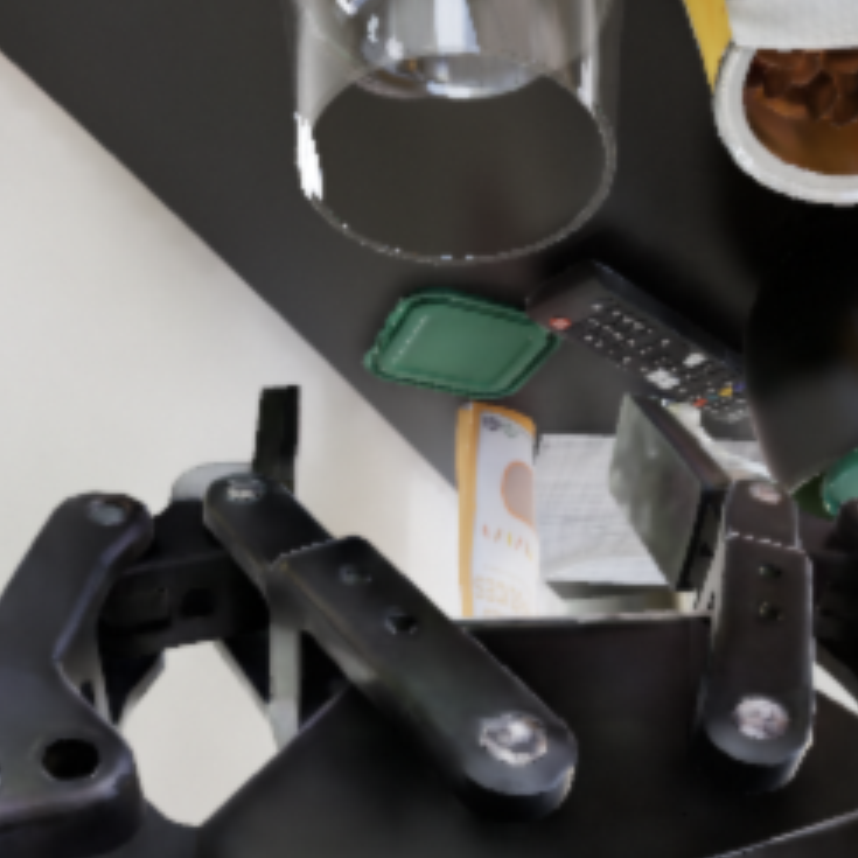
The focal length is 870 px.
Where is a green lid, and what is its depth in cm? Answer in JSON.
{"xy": [485, 337], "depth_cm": 42.9}
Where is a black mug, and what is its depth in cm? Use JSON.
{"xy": [849, 362], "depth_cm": 29.3}
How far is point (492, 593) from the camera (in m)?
0.459
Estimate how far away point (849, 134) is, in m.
0.219
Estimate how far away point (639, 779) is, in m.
0.077
